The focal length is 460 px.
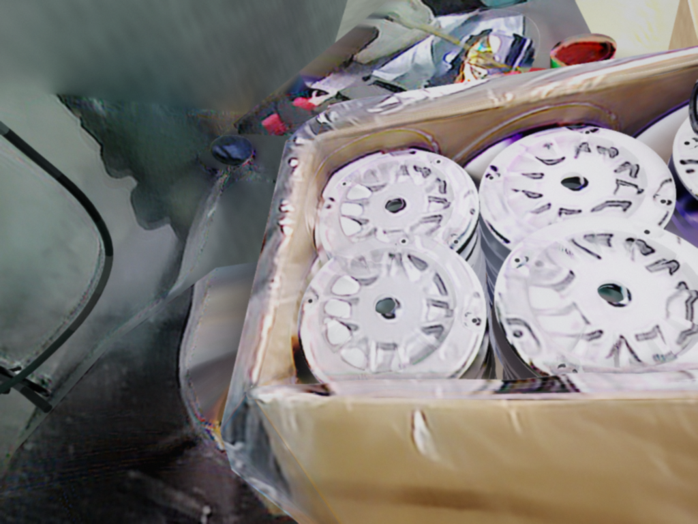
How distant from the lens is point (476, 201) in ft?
1.231

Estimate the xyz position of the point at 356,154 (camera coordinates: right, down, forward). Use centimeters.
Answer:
(0.7, -10.4, 44.1)

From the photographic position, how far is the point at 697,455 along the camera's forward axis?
8.73 inches

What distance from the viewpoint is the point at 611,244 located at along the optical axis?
1.021 ft

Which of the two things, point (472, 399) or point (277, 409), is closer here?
point (472, 399)

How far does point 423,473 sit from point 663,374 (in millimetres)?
135

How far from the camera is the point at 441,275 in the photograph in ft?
1.103

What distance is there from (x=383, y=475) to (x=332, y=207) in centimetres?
22.9

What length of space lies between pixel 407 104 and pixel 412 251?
0.169 meters

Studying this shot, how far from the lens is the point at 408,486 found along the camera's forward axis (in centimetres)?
25.7

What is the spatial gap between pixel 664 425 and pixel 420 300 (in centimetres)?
15.2

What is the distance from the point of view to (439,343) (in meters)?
0.301

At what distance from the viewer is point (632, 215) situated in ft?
1.065

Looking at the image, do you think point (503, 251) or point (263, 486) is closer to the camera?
point (263, 486)

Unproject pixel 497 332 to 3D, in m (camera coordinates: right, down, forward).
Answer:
(0.104, 0.050, 0.320)

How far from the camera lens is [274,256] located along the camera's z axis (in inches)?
14.01

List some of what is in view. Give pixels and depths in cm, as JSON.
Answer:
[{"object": "cable", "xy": [52, 349], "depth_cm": 59.0}, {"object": "white spoked disc", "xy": [437, 322], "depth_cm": 31.4}]

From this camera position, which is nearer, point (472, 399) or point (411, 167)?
point (472, 399)
